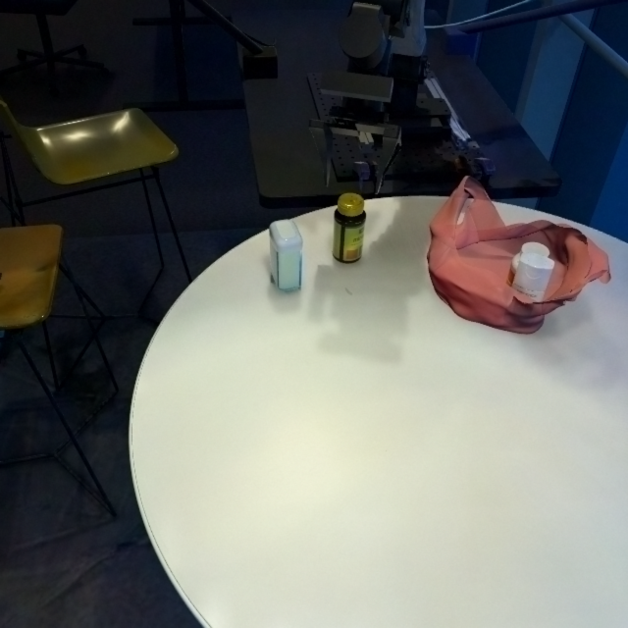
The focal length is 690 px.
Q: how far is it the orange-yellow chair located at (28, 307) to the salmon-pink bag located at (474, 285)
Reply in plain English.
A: The straight-line distance between the orange-yellow chair located at (28, 307) and the salmon-pink bag located at (474, 285) is 97.8 centimeters.
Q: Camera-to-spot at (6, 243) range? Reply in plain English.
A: The camera's distance to the spot at (6, 243) comes out to 169.7 centimeters.
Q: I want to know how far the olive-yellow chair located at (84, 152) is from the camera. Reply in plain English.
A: The z-distance from the camera to the olive-yellow chair located at (84, 152) is 202.8 centimeters.
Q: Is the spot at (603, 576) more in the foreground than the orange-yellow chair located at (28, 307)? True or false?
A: True.
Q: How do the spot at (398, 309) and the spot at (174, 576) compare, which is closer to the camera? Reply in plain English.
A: Between the spot at (398, 309) and the spot at (174, 576), the one more in the foreground is the spot at (174, 576).
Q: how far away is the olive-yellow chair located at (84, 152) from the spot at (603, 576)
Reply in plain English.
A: The Euclidean distance from the spot at (603, 576) to the olive-yellow chair located at (84, 152) measures 178.5 centimeters.
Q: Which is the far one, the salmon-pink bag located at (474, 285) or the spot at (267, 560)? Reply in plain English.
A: When the salmon-pink bag located at (474, 285) and the spot at (267, 560) are compared by camera distance, the farther is the salmon-pink bag located at (474, 285).
